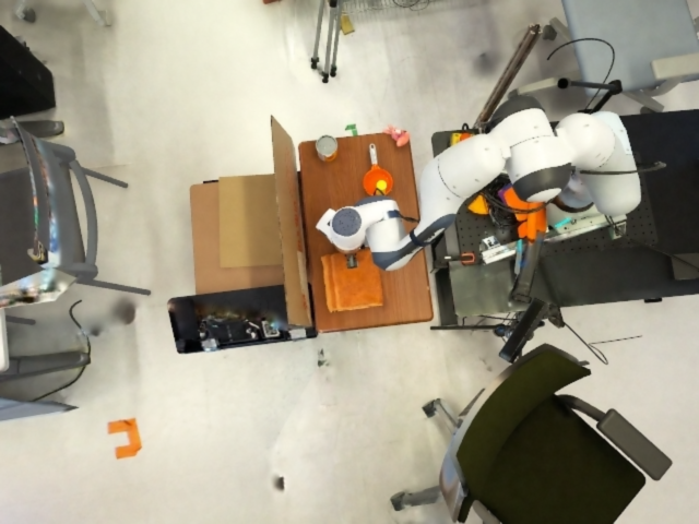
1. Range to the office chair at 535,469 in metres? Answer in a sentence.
The estimated depth of the office chair at 535,469 from the camera is 1.76 m.
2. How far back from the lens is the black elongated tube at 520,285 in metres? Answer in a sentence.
Seen from the camera, the black elongated tube at 520,285 lies at a depth of 1.59 m.
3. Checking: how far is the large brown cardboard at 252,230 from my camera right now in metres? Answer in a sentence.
The depth of the large brown cardboard at 252,230 is 1.76 m.
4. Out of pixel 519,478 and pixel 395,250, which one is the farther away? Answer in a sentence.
Depth comparison of pixel 519,478 and pixel 395,250: the farther is pixel 519,478.
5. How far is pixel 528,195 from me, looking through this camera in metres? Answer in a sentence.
The distance from the camera to pixel 528,195 is 1.04 m.
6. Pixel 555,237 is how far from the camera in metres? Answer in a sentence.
Pixel 555,237 lies at roughly 1.61 m from the camera.
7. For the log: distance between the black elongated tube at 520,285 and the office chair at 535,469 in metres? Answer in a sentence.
The straight-line distance between the black elongated tube at 520,285 and the office chair at 535,469 is 0.65 m.
